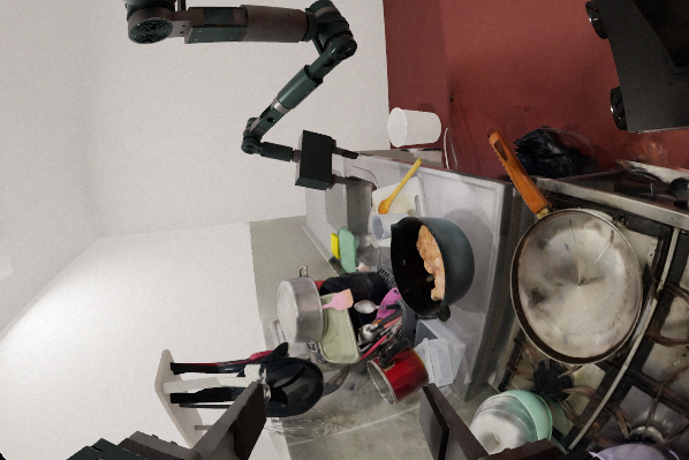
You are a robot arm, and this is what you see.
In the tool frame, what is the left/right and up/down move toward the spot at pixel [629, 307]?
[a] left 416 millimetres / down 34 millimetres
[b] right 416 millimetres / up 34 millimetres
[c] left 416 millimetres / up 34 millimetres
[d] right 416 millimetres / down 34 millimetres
[d]

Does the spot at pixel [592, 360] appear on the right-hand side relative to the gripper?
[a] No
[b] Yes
[b]

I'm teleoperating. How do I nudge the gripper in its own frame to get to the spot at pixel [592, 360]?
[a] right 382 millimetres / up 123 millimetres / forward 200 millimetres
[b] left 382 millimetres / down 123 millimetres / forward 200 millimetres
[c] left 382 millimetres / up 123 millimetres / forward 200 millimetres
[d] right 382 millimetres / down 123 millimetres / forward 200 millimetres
[d]

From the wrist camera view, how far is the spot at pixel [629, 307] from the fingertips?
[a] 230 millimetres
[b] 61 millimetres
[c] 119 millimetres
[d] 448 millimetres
[d]

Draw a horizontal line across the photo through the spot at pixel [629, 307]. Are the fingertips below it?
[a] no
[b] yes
[b]

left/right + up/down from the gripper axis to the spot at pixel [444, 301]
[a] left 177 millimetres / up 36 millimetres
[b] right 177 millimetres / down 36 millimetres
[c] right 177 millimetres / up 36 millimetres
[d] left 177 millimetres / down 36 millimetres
[b]

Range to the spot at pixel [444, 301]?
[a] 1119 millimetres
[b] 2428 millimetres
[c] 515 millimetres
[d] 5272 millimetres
[c]

